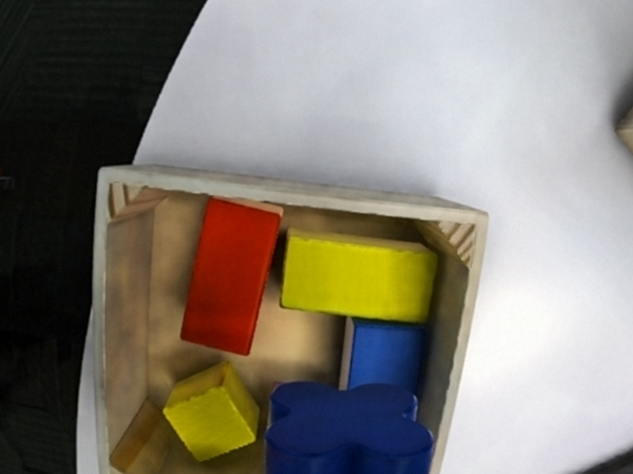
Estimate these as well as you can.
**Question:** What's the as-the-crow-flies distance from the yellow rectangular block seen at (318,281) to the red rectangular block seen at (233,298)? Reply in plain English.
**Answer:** The distance is about 3.3 centimeters.

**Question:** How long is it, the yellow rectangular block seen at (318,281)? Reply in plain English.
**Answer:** About 5.9 centimeters.

